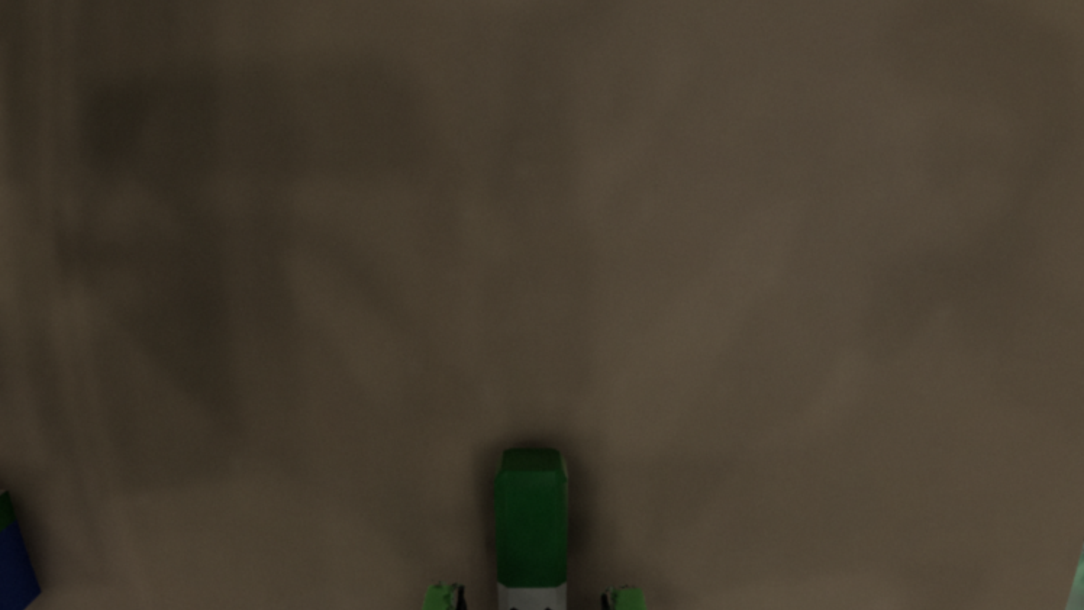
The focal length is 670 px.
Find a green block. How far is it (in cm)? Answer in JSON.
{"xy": [539, 581], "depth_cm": 14.8}
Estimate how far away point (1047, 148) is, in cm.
13.8
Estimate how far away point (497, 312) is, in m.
0.147
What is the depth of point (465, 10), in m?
0.128
